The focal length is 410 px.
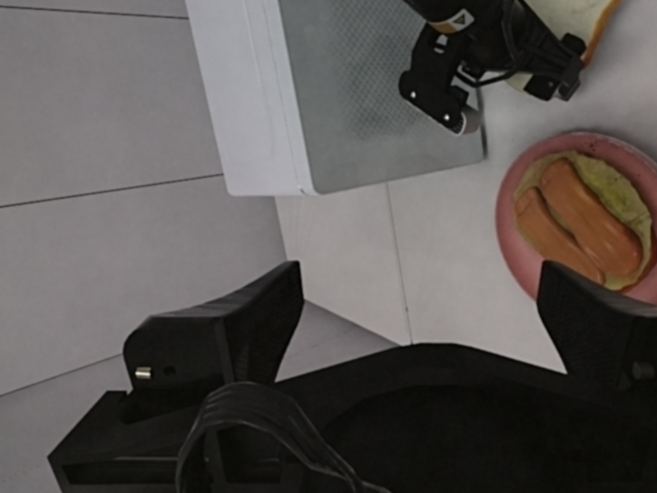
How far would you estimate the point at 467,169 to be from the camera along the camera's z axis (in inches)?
21.29

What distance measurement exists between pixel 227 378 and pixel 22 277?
1143mm

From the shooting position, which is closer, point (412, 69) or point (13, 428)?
point (412, 69)

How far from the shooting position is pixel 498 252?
0.529 meters

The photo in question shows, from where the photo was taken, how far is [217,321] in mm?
109

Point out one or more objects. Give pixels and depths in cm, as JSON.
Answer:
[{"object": "orange-brown meat", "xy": [598, 242], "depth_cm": 36.2}, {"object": "lettuce", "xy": [613, 194], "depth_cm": 34.3}]

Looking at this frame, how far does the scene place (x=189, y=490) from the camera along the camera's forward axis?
0.254 feet

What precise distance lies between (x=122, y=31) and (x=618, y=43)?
1.128m

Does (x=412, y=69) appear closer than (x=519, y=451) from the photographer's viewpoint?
No

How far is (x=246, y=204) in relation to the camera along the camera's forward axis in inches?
49.68

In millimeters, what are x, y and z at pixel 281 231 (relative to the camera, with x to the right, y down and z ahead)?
(-122, -50, 1289)

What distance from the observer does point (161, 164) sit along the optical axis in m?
1.164

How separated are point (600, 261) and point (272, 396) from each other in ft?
1.367

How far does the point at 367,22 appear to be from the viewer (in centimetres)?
40.2

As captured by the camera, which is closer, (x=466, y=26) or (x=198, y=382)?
(x=198, y=382)

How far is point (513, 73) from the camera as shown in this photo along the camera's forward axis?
28.1 centimetres

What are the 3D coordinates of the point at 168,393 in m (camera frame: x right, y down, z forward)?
(-0.038, 0.037, 0.117)

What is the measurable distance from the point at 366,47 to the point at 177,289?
952 mm
